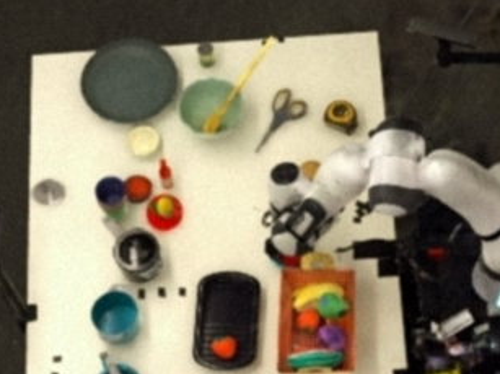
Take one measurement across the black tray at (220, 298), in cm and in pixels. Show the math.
Actual size ≈ 25.4 cm
Edges: (223, 370), (230, 271)
Size in the image = √((230 − 223)² + (370 − 271)²) = 99 px
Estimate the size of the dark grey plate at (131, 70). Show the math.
Actual size ≈ 25.5 cm
Edges: (79, 82), (177, 82)
Size in the image = 177 − 79 = 98 px
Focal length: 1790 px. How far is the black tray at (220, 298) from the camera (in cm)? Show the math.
Depth = focal length × actual size ÷ size in the image = 1790 × 25.4 ÷ 99 = 459.3 cm
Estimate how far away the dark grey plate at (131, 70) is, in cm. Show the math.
Depth = focal length × actual size ÷ size in the image = 1790 × 25.5 ÷ 98 = 465.8 cm
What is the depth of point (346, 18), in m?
5.67
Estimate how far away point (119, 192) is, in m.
4.49
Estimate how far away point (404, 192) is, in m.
3.72
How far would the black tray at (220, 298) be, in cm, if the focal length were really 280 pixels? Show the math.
Depth = focal length × actual size ÷ size in the image = 280 × 25.4 ÷ 99 = 71.8 cm
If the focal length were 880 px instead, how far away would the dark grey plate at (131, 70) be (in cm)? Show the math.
Depth = focal length × actual size ÷ size in the image = 880 × 25.5 ÷ 98 = 229.0 cm
